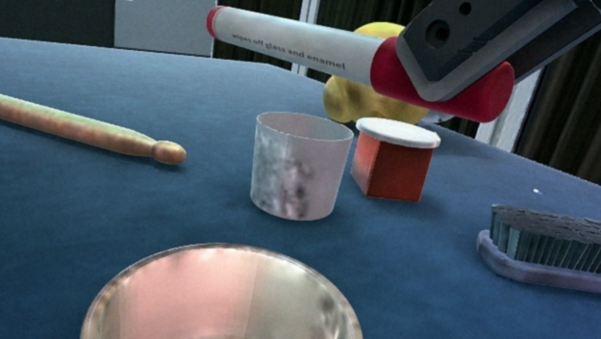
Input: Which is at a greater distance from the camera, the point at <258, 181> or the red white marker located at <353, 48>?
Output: The point at <258, 181> is farther.
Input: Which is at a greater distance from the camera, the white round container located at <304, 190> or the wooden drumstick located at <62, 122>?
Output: The wooden drumstick is farther.
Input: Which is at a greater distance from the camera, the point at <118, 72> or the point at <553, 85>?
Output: The point at <553, 85> is farther.
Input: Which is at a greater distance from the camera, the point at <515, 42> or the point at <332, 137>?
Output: The point at <332, 137> is farther.
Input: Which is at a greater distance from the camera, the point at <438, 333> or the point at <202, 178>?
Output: The point at <202, 178> is farther.
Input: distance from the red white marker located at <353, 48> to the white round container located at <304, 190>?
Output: Approximately 94 mm.
